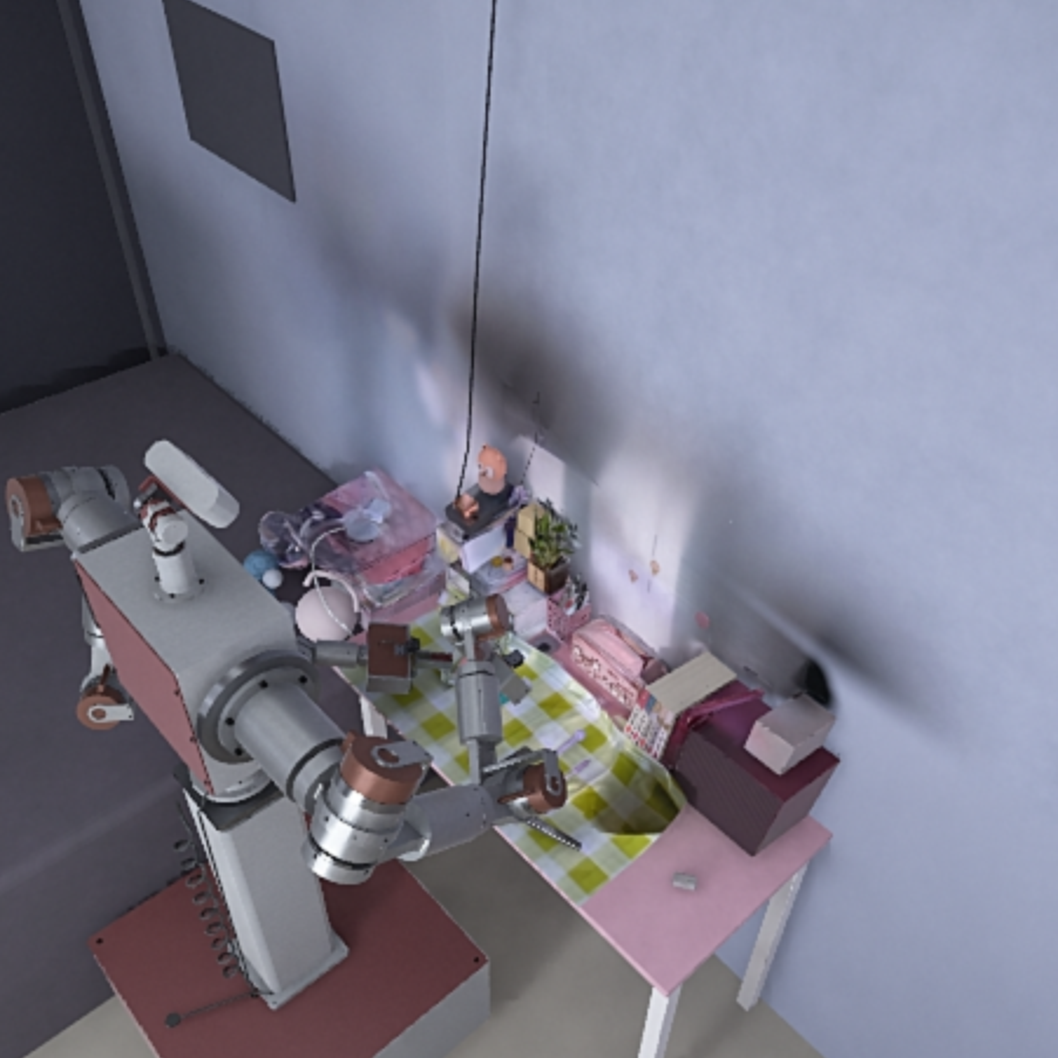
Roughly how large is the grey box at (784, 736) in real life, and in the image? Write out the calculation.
Physical size: about 14.1 cm
Edge pixels: (755, 757), (823, 708)
Size in the image = sqrt((823 - 755)^2 + (757 - 708)^2) = 84 px
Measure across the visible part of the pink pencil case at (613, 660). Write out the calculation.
Physical size: about 11.6 cm
Edge pixels: (595, 682), (631, 640)
Size in the image = sqrt((631 - 595)^2 + (682 - 640)^2) = 55 px
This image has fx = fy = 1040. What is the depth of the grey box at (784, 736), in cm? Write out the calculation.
Distance from the camera = focal length * physical size / size in the image = 1040 * 14.1 / 84 = 174.6 cm
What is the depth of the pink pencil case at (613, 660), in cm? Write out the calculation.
Distance from the camera = focal length * physical size / size in the image = 1040 * 11.6 / 55 = 219.3 cm
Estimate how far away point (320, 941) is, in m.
2.03
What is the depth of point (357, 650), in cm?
203.9
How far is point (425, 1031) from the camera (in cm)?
206.8
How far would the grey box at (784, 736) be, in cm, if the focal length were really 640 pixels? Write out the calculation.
Distance from the camera = focal length * physical size / size in the image = 640 * 14.1 / 84 = 107.4 cm
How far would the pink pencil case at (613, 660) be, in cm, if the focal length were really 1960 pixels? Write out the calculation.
Distance from the camera = focal length * physical size / size in the image = 1960 * 11.6 / 55 = 413.4 cm
